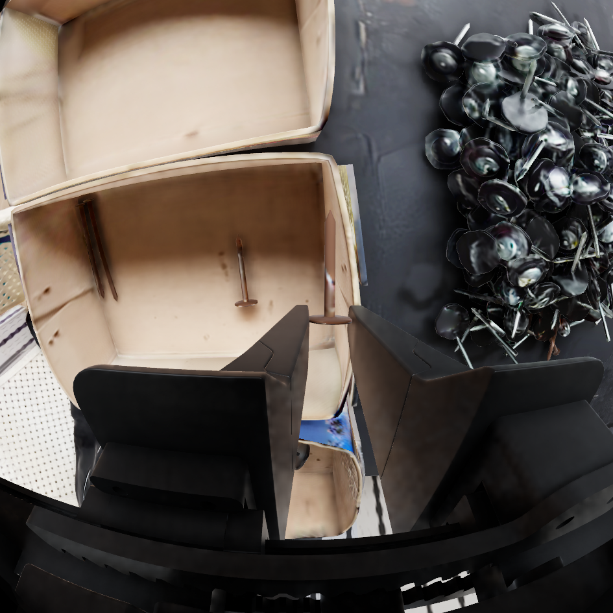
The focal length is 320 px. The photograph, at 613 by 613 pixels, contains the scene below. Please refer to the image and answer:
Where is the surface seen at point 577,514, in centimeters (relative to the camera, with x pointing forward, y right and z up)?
(2.5, 3.5, -2.7)

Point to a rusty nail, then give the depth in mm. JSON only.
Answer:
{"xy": [331, 239], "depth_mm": 101}

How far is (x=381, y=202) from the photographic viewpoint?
18.9cm

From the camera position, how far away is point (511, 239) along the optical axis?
0.484ft

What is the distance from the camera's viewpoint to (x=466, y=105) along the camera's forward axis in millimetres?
139

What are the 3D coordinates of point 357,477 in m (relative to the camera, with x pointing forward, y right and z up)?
(0.188, 0.033, -0.111)

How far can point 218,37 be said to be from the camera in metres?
0.140

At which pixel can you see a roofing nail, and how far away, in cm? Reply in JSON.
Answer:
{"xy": [548, 204], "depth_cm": 13.9}

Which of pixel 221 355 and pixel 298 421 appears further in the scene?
pixel 221 355

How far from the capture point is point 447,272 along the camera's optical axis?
20.8 centimetres

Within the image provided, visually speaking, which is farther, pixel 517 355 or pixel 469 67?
pixel 517 355

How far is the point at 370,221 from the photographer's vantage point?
194 mm

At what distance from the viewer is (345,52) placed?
149mm

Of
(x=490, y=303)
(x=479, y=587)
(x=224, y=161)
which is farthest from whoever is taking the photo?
(x=490, y=303)

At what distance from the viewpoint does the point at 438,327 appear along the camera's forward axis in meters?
0.213

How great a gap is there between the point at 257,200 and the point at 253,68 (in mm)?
82

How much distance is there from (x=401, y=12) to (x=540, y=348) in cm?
28.6

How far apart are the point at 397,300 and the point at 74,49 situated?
29.5 centimetres

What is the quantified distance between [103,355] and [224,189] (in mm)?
153
